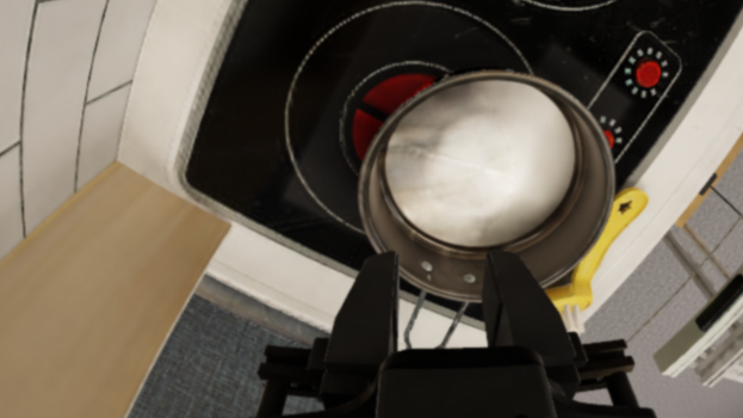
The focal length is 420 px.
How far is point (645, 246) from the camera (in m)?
0.20
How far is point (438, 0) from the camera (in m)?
0.15
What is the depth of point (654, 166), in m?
0.18
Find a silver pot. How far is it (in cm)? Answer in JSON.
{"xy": [434, 171], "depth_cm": 17.7}
